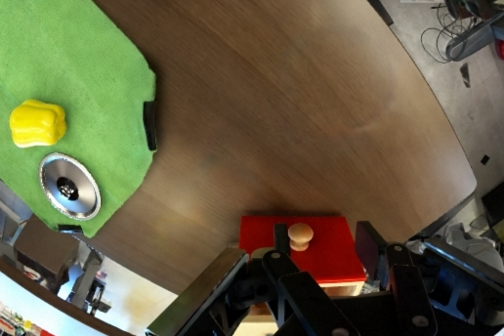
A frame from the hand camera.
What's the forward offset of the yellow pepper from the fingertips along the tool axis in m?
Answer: 0.037 m
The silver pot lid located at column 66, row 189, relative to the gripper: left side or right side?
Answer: left
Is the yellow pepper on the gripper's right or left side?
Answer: left
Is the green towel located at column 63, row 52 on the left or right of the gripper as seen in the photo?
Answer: left
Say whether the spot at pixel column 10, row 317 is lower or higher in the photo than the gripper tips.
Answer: lower
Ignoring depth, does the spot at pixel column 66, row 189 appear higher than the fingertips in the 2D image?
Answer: yes
